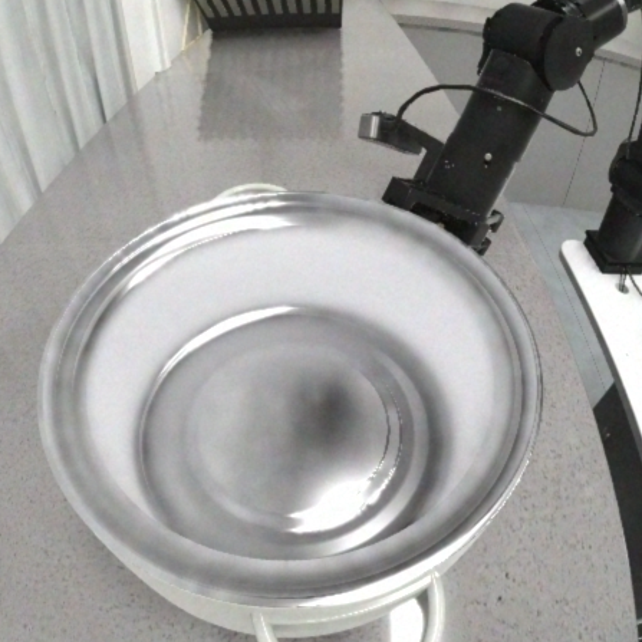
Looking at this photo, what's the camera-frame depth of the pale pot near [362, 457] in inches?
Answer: 9.8 inches
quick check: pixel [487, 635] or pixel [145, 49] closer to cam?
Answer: pixel [487, 635]
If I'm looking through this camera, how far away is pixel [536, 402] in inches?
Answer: 7.0 inches
